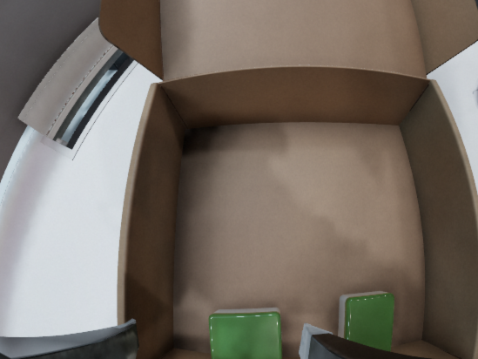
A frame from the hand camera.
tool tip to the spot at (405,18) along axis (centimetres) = 0.8
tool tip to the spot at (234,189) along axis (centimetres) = 9.5
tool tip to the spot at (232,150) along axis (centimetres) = 10.0
